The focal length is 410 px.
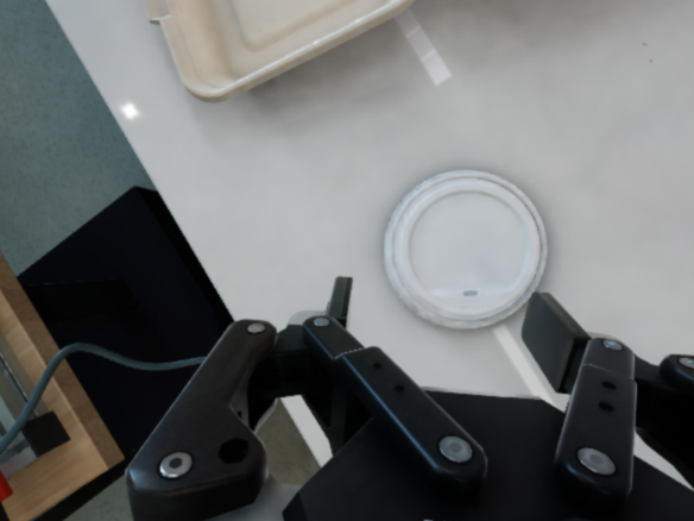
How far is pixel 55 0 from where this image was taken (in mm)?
281

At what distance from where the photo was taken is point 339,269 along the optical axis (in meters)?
0.25

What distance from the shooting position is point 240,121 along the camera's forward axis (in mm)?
261

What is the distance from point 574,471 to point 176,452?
2.81 inches

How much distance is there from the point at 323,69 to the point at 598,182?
0.17 m

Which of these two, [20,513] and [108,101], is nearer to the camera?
[108,101]

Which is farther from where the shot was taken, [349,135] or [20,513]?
[20,513]

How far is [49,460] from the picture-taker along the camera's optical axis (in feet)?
1.38

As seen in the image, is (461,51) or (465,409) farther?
(461,51)

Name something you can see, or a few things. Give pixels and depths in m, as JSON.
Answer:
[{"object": "white plastic lid", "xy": [466, 245], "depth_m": 0.222}]

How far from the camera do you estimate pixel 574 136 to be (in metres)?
0.23

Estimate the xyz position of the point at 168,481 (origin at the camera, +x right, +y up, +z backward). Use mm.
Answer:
(-30, -37, -68)

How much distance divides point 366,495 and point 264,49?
255 millimetres

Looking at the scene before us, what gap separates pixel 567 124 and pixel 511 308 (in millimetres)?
109

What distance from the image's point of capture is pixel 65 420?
16.43 inches

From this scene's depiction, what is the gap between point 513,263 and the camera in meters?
0.22

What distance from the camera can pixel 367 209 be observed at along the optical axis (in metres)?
0.25

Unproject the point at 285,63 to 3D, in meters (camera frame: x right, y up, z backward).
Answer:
(-0.032, 0.103, -0.217)
